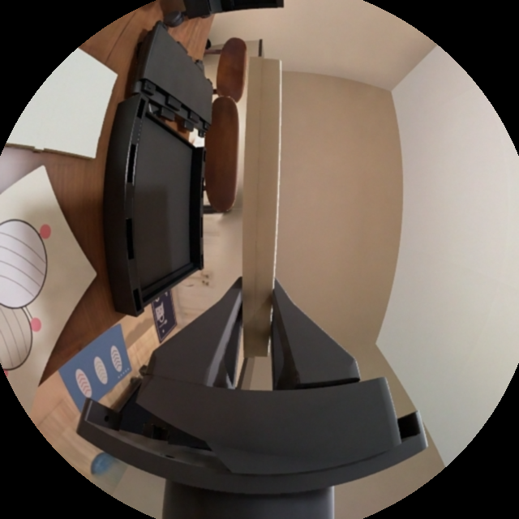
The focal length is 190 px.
Need depth of the black tray at (161,176) from the camera. Answer in a sentence. The black tray at (161,176) sits 35.2cm from the camera.
Where's the black tray at (161,176) relative to the claw, left or right? Answer in a sentence. To center on the black tray at (161,176), the arm must translate left.
